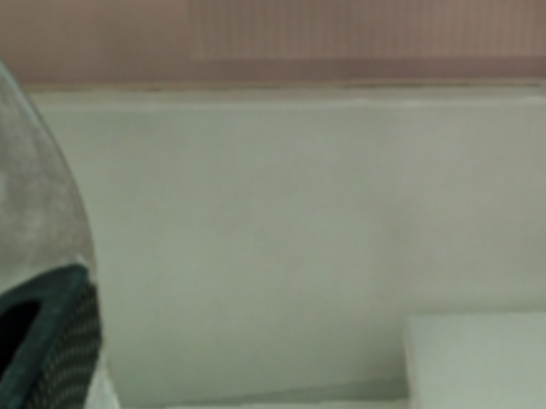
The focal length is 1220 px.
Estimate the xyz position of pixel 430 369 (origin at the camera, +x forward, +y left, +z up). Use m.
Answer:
(0.380, -0.050, -0.052)

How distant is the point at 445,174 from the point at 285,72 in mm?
62

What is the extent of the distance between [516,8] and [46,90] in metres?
0.15

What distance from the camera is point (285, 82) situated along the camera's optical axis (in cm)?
39.1

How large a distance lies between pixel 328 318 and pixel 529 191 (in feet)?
0.28

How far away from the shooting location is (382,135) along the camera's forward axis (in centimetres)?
38.8

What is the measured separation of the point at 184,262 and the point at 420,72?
102 mm

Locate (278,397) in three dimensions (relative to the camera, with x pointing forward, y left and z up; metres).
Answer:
(0.448, -0.002, -0.071)

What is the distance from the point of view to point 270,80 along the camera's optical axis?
393mm

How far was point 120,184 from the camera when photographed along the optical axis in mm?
399

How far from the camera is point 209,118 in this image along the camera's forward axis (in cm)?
38.5

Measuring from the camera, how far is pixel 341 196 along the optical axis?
0.40m

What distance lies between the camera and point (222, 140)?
390 mm

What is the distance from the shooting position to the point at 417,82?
1.278 ft

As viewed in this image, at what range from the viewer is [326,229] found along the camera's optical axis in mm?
408

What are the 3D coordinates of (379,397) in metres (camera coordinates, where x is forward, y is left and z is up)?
(0.449, -0.039, -0.072)

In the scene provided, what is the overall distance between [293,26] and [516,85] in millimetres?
74
